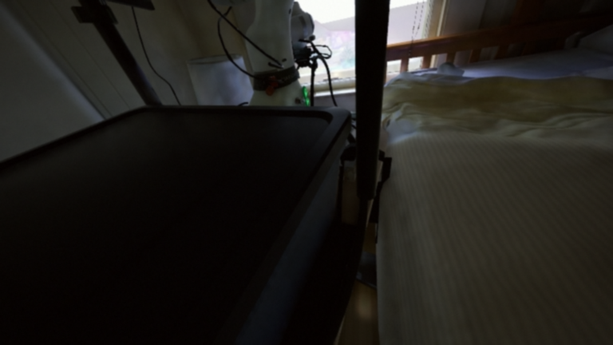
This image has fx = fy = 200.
**Which object, the white pillow @ (599, 44) or the surface at (102, 16), has more distance to the camera?**
white pillow @ (599, 44)

**I need to know which of the surface at (601, 247) and the surface at (88, 262) is farther from the camera.**
surface at (601, 247)

**How far is the surface at (102, 16) to the white pillow @ (599, 44) (metres)?**
1.560

**Estimate the camera's range to the surface at (157, 56). Give it in metres.**
0.994

